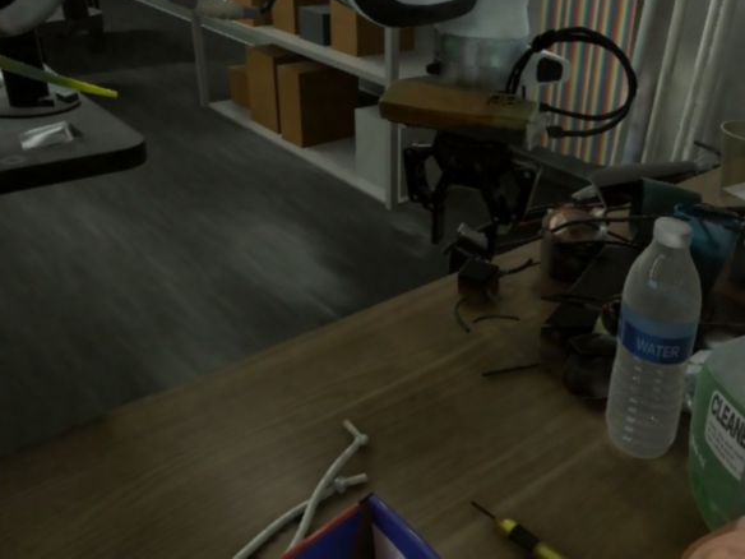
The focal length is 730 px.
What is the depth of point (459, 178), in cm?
73.9
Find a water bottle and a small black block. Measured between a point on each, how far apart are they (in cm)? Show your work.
Water bottle: pixel (651, 329), depth ≈ 53.9 cm
Small black block: pixel (475, 286), depth ≈ 78.9 cm
Offset in the image plane ≈ 13.3 cm
Depth offset = 78.9 - 53.9 = 25.0 cm
Straight-line distance = sqrt(offset in the image plane^2 + depth offset^2) = sqrt(13.3^2 + 25.0^2) = 28.3 cm
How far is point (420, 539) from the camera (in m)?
0.23
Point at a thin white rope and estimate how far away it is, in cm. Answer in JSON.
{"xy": [332, 471], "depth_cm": 54.8}
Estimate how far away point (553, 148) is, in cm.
261.1
